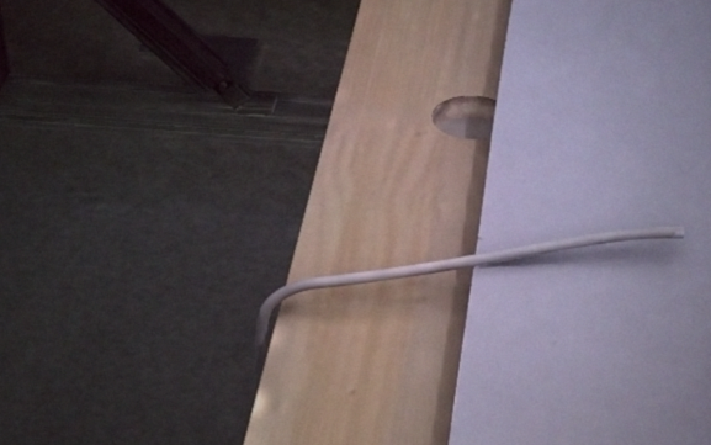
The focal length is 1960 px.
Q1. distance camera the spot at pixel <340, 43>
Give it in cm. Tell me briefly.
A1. About 242.9 cm from the camera.

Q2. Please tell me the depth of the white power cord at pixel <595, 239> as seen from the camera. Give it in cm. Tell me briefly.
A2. Looks like 99.9 cm.

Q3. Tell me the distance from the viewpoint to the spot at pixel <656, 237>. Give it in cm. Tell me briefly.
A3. Looks like 100.0 cm.

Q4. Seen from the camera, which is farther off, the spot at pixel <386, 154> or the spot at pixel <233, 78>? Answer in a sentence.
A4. The spot at pixel <233, 78> is deeper.

